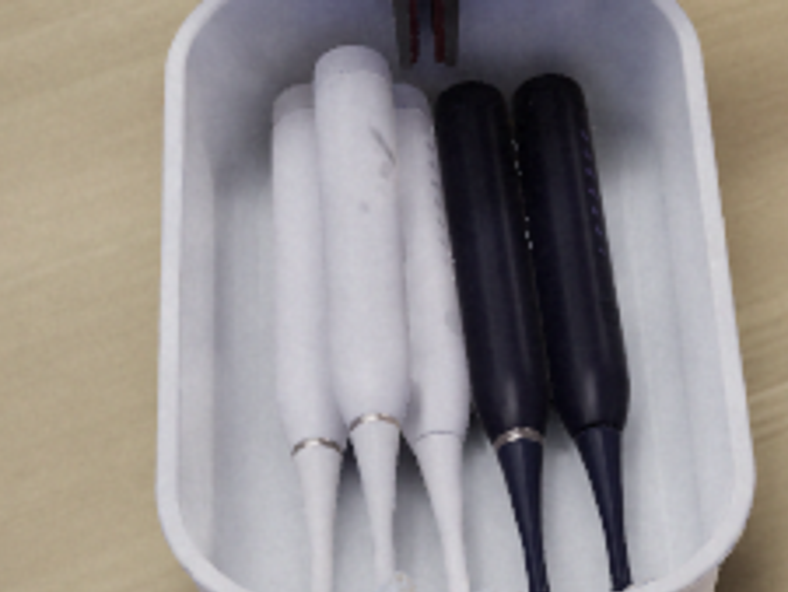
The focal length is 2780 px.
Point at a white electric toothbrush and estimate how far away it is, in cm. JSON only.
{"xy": [341, 141], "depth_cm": 83.7}
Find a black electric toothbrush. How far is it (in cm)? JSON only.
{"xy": [488, 281], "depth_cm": 83.2}
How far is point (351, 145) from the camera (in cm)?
83.5
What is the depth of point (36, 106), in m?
0.915
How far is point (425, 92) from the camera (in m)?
0.896
